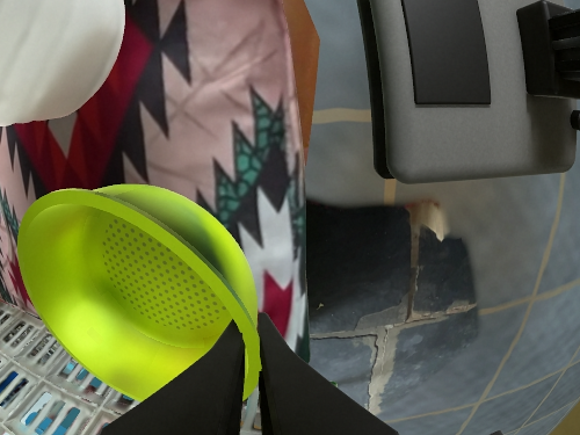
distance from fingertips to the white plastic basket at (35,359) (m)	0.203
